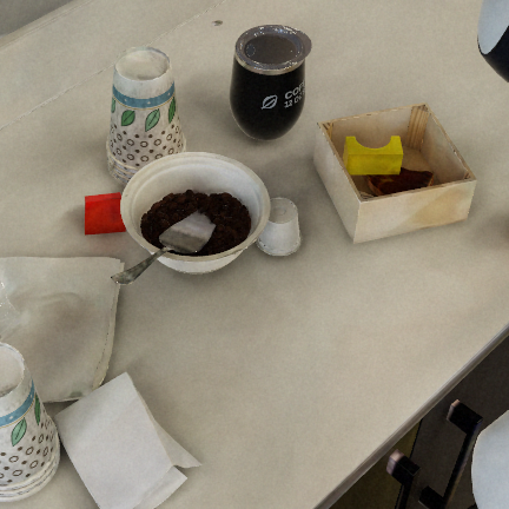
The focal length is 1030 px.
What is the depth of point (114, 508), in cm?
87.9
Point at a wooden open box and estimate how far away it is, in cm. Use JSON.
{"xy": [362, 219], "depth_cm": 108.1}
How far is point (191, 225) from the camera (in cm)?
108.9
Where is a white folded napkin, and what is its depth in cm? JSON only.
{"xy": [105, 460], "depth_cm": 89.7}
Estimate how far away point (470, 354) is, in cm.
101.2
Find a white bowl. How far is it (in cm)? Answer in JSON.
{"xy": [246, 184], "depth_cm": 109.7}
